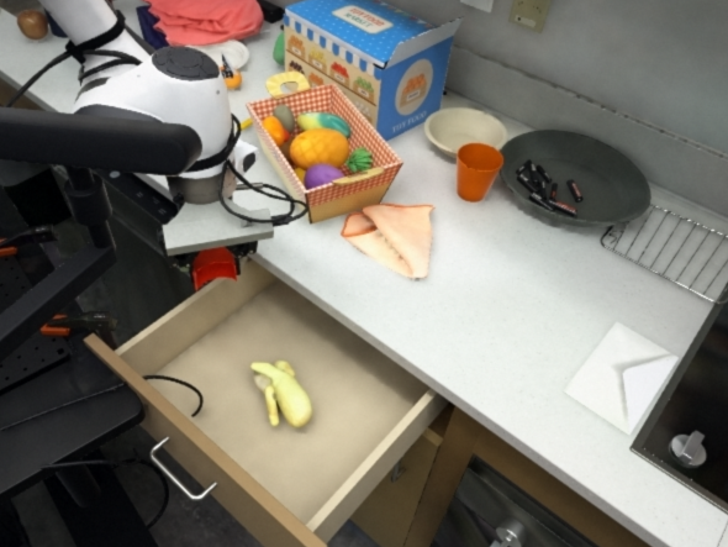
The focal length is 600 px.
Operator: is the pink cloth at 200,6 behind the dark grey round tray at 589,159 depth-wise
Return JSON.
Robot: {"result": true}
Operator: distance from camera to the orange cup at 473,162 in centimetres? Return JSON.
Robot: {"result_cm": 110}
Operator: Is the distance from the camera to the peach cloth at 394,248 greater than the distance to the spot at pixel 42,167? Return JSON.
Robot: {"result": false}
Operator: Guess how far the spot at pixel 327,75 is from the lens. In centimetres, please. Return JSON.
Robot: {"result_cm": 118}
